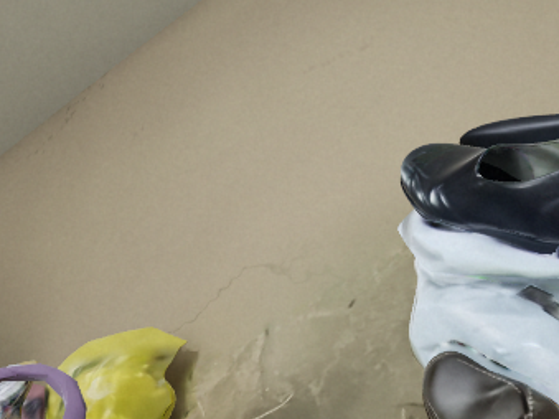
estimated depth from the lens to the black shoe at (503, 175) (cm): 61
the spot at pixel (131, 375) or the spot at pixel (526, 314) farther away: spot at pixel (131, 375)
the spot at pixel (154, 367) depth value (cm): 81
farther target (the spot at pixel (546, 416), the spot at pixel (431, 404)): spot at pixel (431, 404)
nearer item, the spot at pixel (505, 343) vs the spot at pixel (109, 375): spot at pixel (505, 343)
